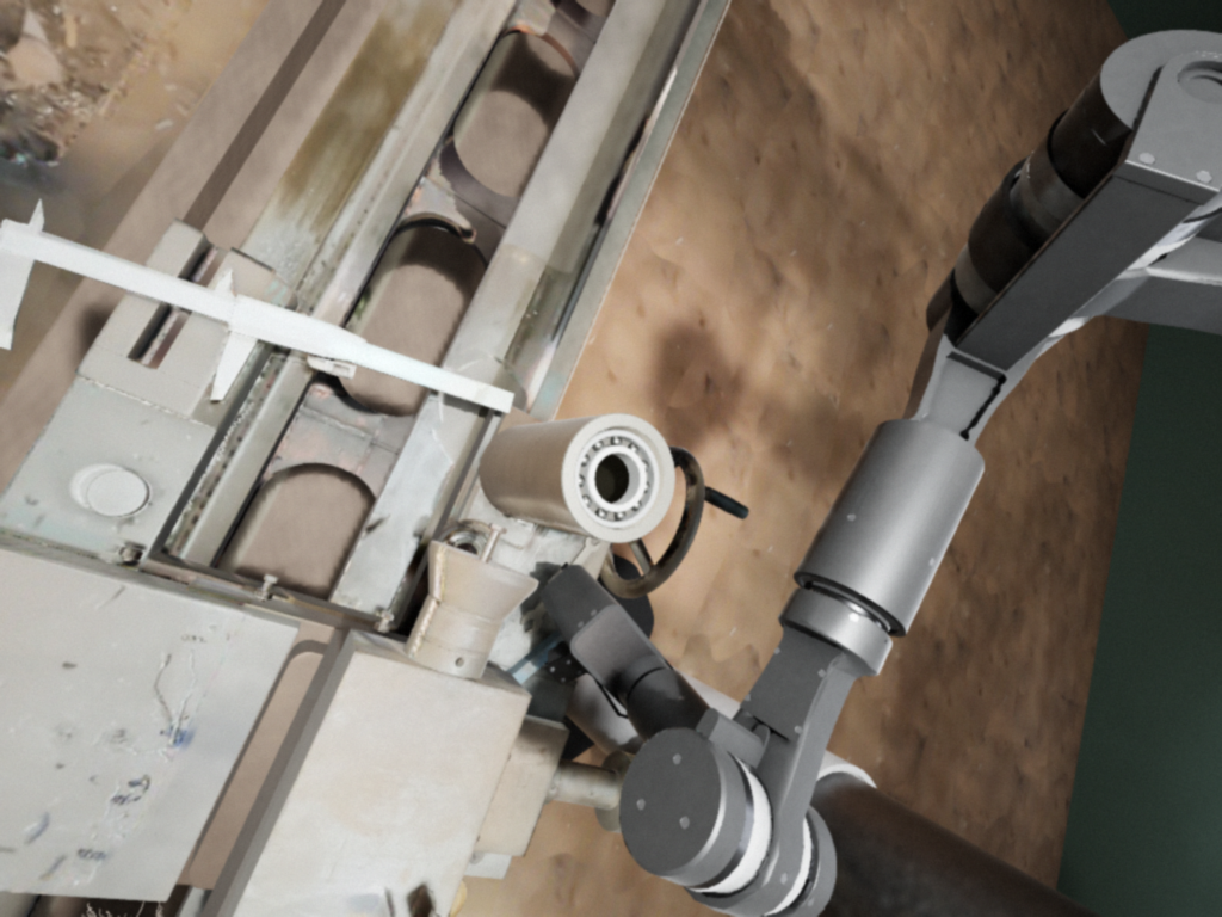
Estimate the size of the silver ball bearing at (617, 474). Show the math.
Physical size: about 7.0 cm
Edges: (617, 429), (617, 528)
Size in pixels = 528 - 429 = 99 px
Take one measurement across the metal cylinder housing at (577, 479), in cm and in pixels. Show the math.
Physical size: about 8.4 cm
Edges: (577, 417), (577, 534)
Size in pixels = 534 - 417 = 117 px
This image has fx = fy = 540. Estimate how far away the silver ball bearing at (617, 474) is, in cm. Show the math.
Distance = focal length * physical size / size in pixels = 540 * 7.0 / 99 = 38.2 cm
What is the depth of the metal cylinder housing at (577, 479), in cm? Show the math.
Distance = focal length * physical size / size in pixels = 540 * 8.4 / 117 = 38.8 cm
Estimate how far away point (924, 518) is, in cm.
27.1
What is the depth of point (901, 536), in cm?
26.8
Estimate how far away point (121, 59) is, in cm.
96.5
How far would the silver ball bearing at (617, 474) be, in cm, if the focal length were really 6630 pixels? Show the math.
Distance = focal length * physical size / size in pixels = 6630 * 7.0 / 99 = 468.8 cm
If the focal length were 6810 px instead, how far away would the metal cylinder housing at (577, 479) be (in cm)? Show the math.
Distance = focal length * physical size / size in pixels = 6810 * 8.4 / 117 = 488.9 cm
